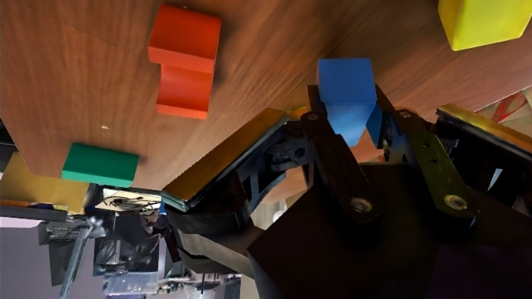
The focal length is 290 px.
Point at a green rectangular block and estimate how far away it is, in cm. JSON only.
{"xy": [101, 164], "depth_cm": 28.3}
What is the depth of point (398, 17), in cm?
15.4
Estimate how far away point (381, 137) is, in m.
0.140
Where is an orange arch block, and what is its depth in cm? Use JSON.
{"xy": [177, 33], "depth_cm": 13.7}
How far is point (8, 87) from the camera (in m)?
0.201
